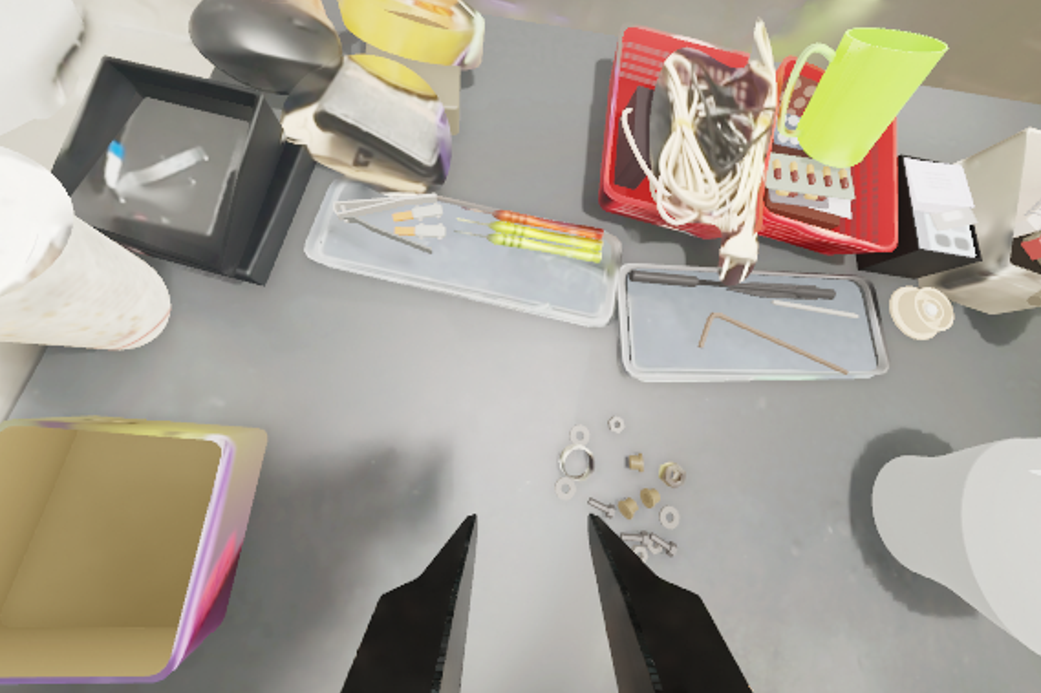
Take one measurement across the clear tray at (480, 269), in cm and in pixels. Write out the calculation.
True size ≈ 25.4 cm
Opposite edges: (316, 216), (618, 283)
Apparent size = √((618 − 316)² + (283 − 216)²) = 309 px
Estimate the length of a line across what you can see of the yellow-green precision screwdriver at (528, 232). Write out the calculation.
True size ≈ 12.4 cm
Opposite edges: (457, 219), (601, 246)
Apparent size = √((601 − 457)² + (246 − 219)²) = 147 px
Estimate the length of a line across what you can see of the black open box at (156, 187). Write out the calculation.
True size ≈ 12.2 cm
Opposite edges: (133, 248), (199, 76)
Apparent size = √((199 − 133)² + (248 − 76)²) = 184 px
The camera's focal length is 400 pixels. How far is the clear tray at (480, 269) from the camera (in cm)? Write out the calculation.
Depth = focal length × true size ÷ apparent size = 400 × 25.4 ÷ 309 = 32.9 cm
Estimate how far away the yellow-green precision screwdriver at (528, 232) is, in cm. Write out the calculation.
Depth = focal length × true size ÷ apparent size = 400 × 12.4 ÷ 147 = 33.7 cm
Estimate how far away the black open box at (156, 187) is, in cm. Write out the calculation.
Depth = focal length × true size ÷ apparent size = 400 × 12.2 ÷ 184 = 26.5 cm
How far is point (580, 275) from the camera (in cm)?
34.7
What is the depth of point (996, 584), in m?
0.24
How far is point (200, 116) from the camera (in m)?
0.30
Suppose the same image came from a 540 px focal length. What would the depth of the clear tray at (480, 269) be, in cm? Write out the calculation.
Depth = focal length × true size ÷ apparent size = 540 × 25.4 ÷ 309 = 44.4 cm
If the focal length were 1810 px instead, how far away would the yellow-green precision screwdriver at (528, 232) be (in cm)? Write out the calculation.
Depth = focal length × true size ÷ apparent size = 1810 × 12.4 ÷ 147 = 152.7 cm
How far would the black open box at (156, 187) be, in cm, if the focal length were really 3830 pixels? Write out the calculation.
Depth = focal length × true size ÷ apparent size = 3830 × 12.2 ÷ 184 = 253.9 cm
